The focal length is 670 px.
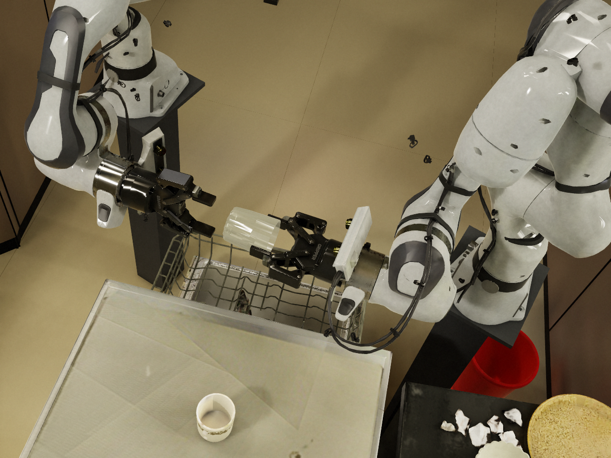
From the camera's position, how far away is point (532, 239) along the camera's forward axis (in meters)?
1.215

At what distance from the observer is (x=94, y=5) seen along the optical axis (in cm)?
102.4

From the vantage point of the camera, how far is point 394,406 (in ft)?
6.346

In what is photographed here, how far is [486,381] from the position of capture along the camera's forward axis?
2.002 metres

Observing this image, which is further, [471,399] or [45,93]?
[471,399]

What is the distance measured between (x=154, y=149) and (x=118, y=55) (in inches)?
14.69

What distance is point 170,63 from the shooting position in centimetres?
162.8

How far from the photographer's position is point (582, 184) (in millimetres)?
1042

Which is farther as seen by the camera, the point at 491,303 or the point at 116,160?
the point at 491,303

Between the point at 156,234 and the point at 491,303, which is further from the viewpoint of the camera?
the point at 156,234

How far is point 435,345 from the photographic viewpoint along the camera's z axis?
1.614 meters

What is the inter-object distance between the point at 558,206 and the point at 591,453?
50.5cm

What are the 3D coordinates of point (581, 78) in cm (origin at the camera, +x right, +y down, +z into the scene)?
(35.1, -19.1, 85.1)

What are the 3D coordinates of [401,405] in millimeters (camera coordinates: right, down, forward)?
(185, 340, 1285)

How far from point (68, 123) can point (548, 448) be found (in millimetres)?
1026

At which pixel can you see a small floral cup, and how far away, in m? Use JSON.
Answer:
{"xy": [211, 421], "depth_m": 1.197}

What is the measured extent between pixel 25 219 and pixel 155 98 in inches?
39.49

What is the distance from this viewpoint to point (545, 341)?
7.830 feet

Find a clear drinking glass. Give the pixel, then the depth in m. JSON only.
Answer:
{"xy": [236, 232], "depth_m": 1.152}

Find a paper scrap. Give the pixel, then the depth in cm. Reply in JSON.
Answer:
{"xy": [475, 433], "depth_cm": 124.3}
